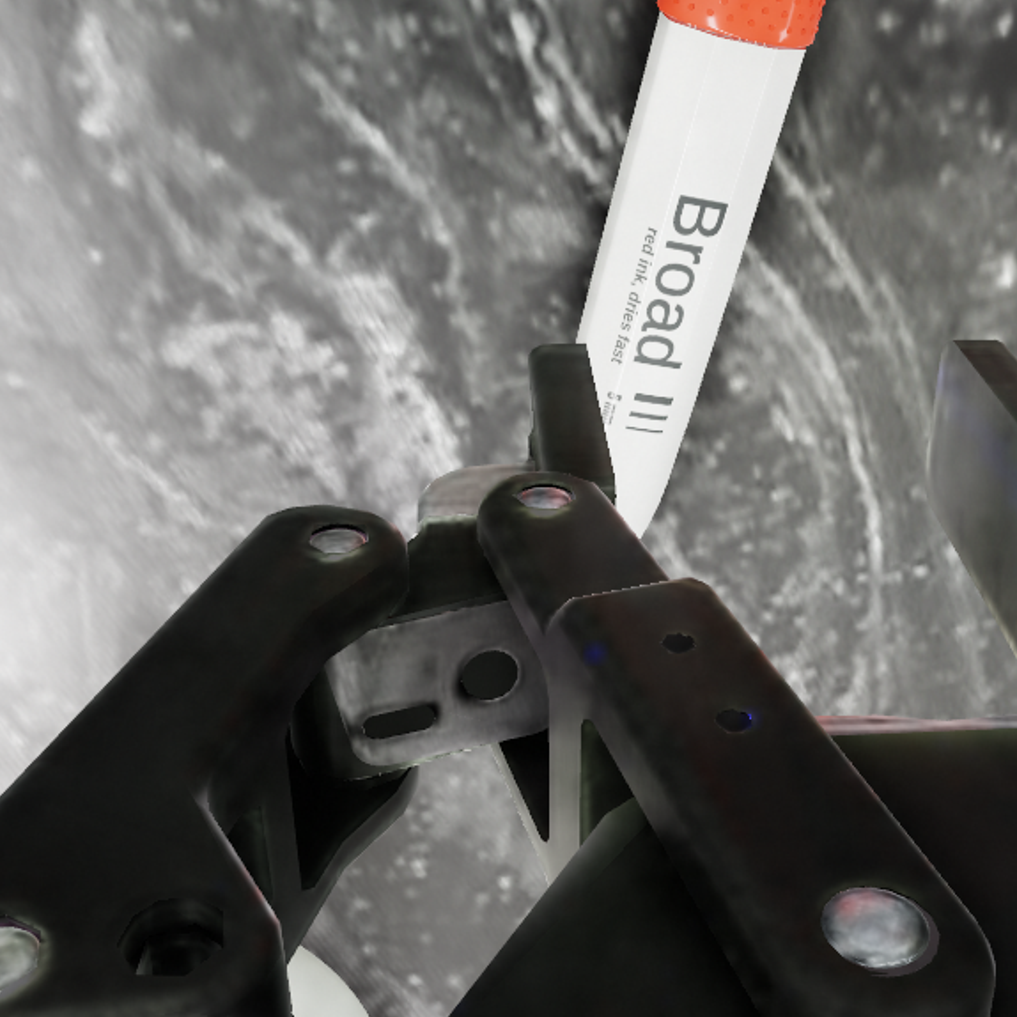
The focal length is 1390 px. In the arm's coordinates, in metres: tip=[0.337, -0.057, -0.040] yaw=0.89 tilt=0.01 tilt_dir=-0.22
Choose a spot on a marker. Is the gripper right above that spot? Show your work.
Marker: pixel (661, 204)
Where the gripper would land: (711, 290)
Offset right in the picture ≈ -0.009 m
Offset up in the picture ≈ 0.014 m
Picture right, in the arm's axes = (cos(yaw), sin(yaw)) = (cos(0.89), sin(0.89)) = (0.629, 0.777)
Picture up, in the arm's axes = (-sin(yaw), cos(yaw)) = (-0.777, 0.629)
Move = offset right × picture right + offset up × picture up = -0.009 × (0.629, 0.777) + 0.014 × (-0.777, 0.629) = (-0.017, 0.002) m
Target = tip + move = (0.337, -0.057) + (-0.017, 0.002) = (0.320, -0.055) m
Length of the move = √((-0.017)² + 0.002²) = 0.017 m
Lined up (within 0.02 m)? 0.017 < 0.02, so yes
